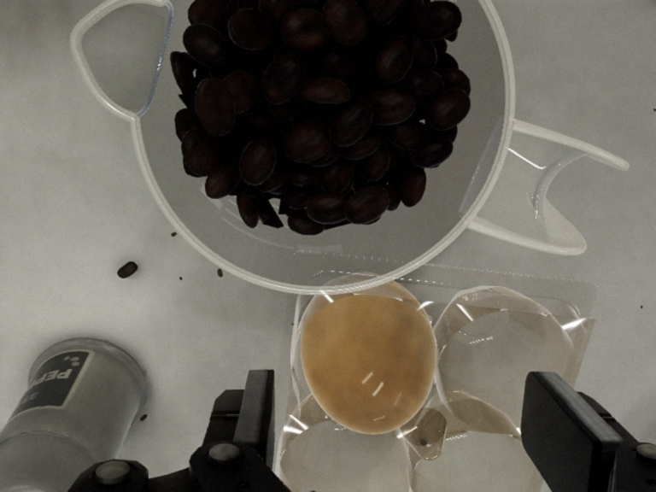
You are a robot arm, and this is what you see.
What depth does the camera see the egg at [371, 356] at? A rough figure will do. Reply in plain English. Answer: The depth at the egg at [371, 356] is 0.19 m.
Please estimate how far pixel [289, 65] lies from the egg at [371, 356]. A rough figure will do. Reply in plain English. Answer: The Euclidean distance from pixel [289, 65] to the egg at [371, 356] measures 0.09 m.
How far away from the viewer does pixel [289, 65] sit? A rough figure will do. Reply in plain English. Answer: Pixel [289, 65] has a depth from the camera of 0.14 m.
distance from camera to pixel [583, 129]? A rough figure will do. Reply in plain English. Answer: Seen from the camera, pixel [583, 129] lies at a depth of 0.23 m.
